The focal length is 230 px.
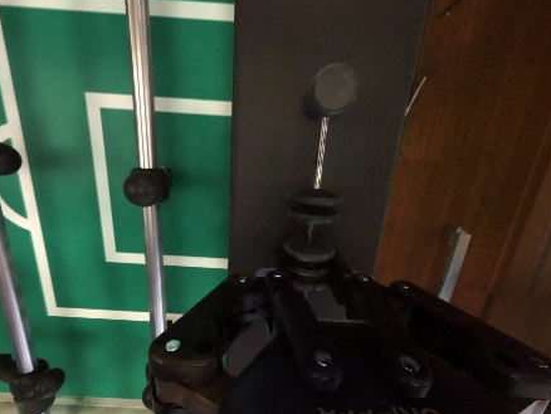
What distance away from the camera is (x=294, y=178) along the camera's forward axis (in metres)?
0.167

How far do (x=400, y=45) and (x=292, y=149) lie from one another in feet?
0.295

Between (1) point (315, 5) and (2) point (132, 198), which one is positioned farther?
(2) point (132, 198)

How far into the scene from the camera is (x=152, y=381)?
0.238 feet

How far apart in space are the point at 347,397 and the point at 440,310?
65mm

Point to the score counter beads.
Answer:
(302,266)

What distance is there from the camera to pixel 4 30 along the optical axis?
9.14 inches

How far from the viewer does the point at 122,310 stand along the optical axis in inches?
12.16

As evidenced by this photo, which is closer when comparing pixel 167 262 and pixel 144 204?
pixel 144 204

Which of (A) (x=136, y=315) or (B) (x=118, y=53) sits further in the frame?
(A) (x=136, y=315)

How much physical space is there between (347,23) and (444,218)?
1.189 m

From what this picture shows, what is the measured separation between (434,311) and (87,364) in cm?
46.2

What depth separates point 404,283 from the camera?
12.3 cm

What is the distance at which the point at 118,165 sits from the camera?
0.267m

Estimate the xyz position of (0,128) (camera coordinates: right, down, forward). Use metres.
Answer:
(-0.316, -0.089, 0.251)

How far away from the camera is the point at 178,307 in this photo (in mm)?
312

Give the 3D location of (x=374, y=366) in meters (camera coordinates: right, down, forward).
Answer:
(0.031, 0.051, 0.073)

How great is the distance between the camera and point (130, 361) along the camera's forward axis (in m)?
0.328
